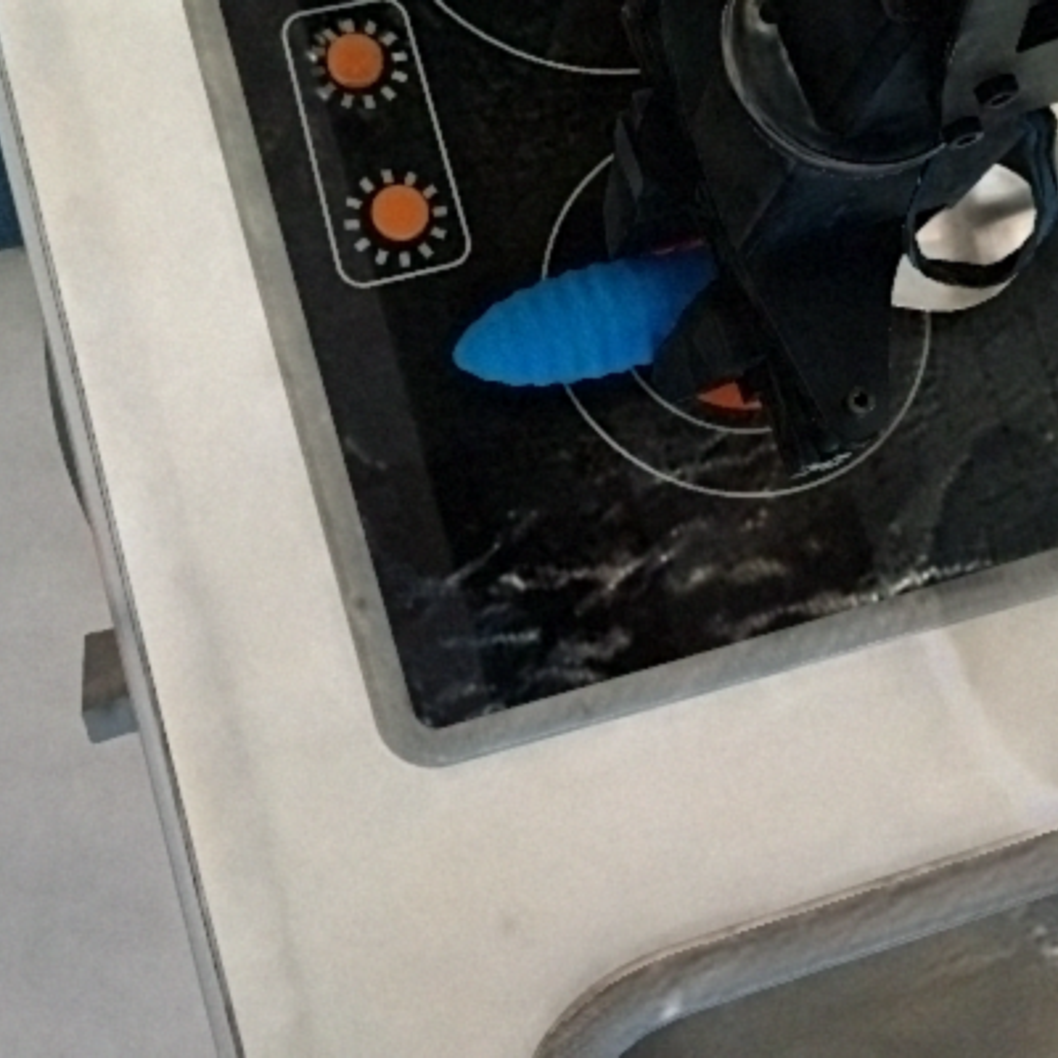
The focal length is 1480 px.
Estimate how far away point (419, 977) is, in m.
0.306
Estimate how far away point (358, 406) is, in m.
0.323
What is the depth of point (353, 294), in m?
0.328
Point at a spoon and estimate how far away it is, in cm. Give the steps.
Pixel: (569, 337)
Edges: (573, 270), (597, 378)
Size in the image = √((597 − 573)² + (378 − 270)²) = 111 px
True size ≈ 2.3 cm
Depth = focal length × true size / size in the image = 1480 × 2.3 / 111 = 30.7 cm
